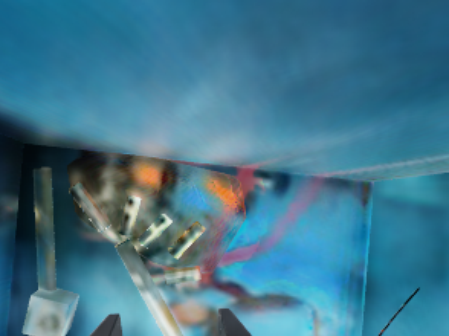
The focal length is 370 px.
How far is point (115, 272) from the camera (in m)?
0.112
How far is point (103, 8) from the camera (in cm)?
3.2
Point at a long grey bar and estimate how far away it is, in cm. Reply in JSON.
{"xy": [170, 326], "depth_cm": 10.9}
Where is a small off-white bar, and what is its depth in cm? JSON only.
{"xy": [158, 225], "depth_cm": 10.9}
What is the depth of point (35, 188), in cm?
10.7
